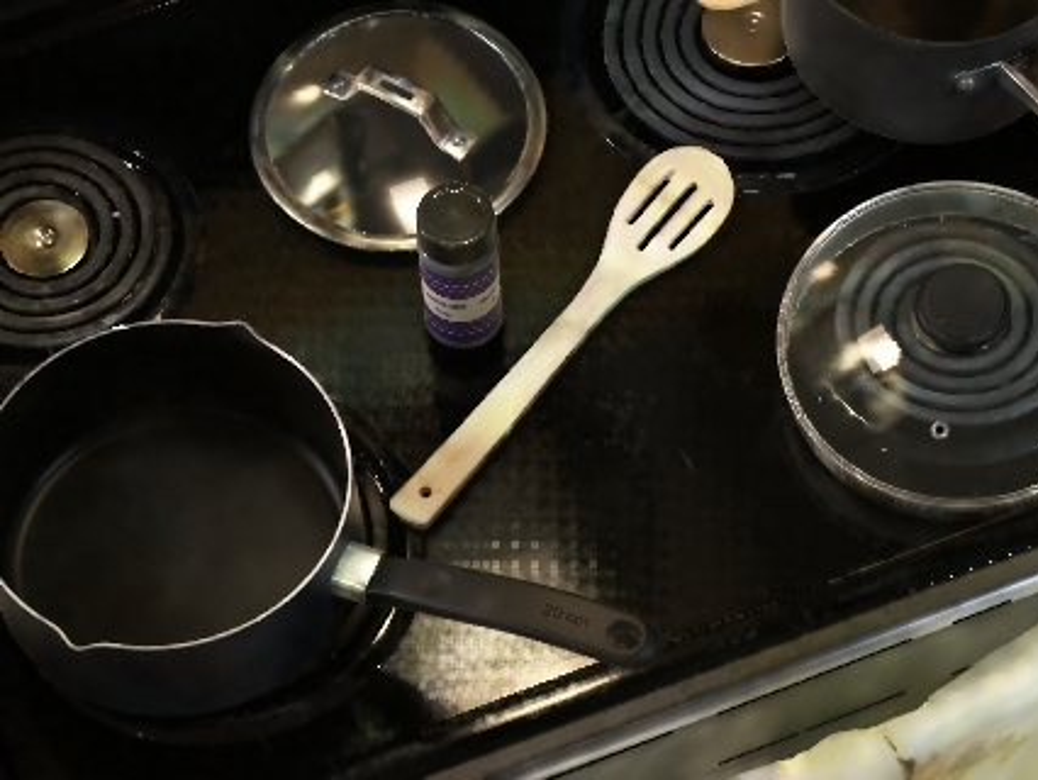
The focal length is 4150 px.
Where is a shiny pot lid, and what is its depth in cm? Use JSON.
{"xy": [347, 179], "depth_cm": 244.3}
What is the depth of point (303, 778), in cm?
225.9
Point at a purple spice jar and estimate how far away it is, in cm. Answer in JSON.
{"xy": [476, 293], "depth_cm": 235.0}
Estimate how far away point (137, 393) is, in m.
2.348
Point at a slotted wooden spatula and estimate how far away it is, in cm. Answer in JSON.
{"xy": [481, 427], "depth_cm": 236.3}
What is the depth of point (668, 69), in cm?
254.6
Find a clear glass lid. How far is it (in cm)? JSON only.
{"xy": [978, 398], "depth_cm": 231.6}
